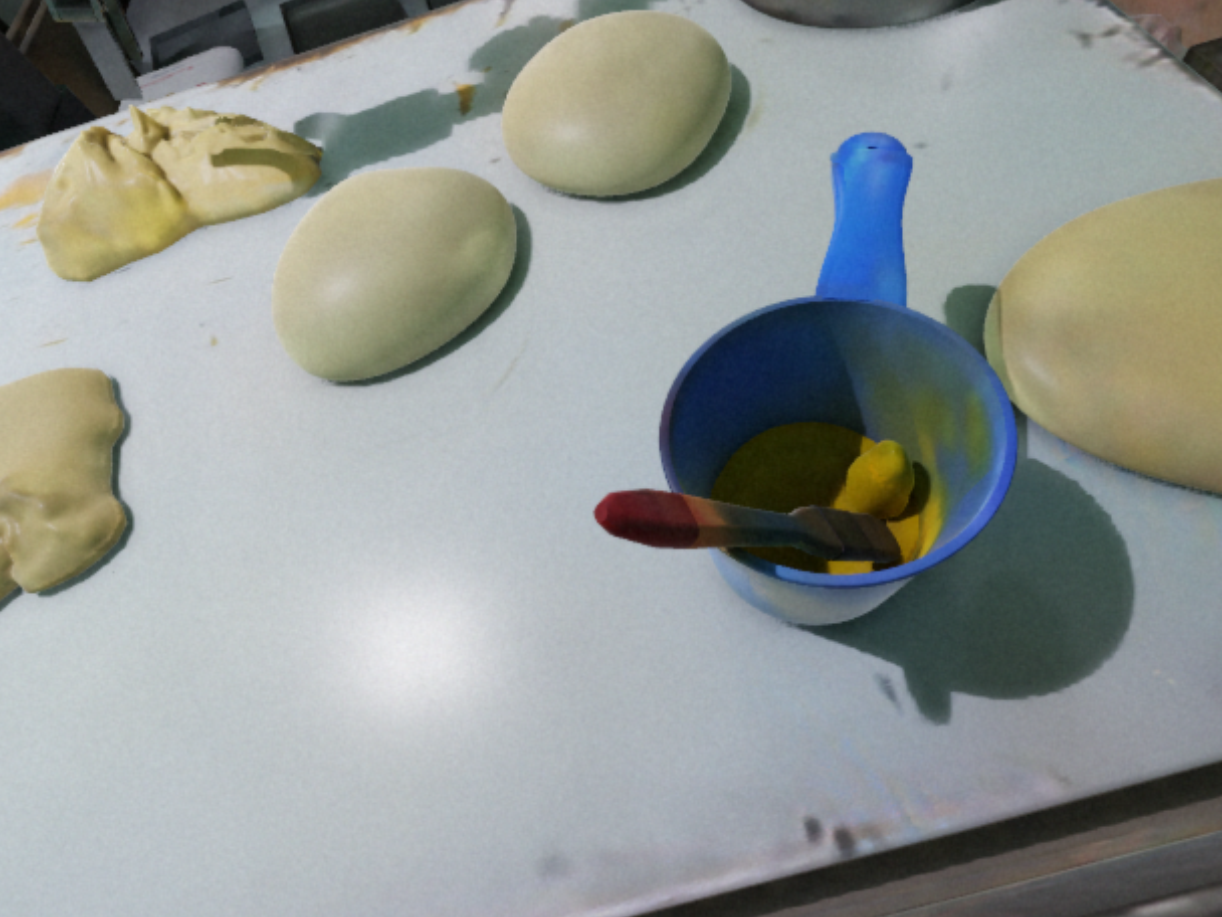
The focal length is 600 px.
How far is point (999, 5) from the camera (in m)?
0.549
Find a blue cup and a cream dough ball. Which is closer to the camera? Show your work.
Blue cup: pixel (851, 354), depth ≈ 30.9 cm
Cream dough ball: pixel (354, 258), depth ≈ 44.5 cm
Depths: 30.9 < 44.5
Closer: blue cup
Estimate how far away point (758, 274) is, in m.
0.459
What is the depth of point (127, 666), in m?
0.402
